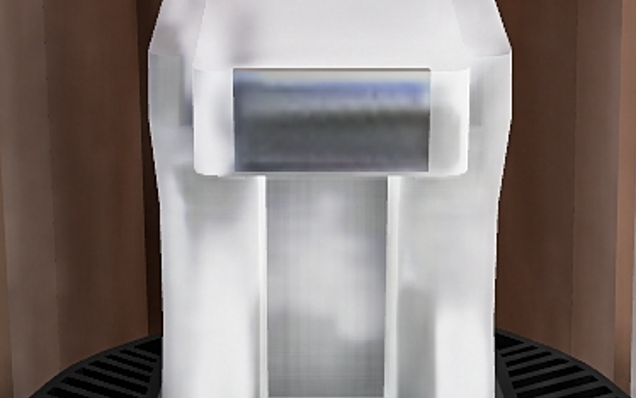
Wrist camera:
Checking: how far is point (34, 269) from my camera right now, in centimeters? Point (34, 269) sits about 20.9 cm away.
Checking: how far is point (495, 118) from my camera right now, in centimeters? Point (495, 118) sits about 14.5 cm away.
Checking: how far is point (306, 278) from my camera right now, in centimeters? Point (306, 278) sits about 18.9 cm away.
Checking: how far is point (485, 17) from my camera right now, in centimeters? Point (485, 17) sits about 15.4 cm away.
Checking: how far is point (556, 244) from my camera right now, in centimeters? Point (556, 244) sits about 25.2 cm away.
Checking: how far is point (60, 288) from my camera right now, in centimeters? Point (60, 288) sits about 24.1 cm away.
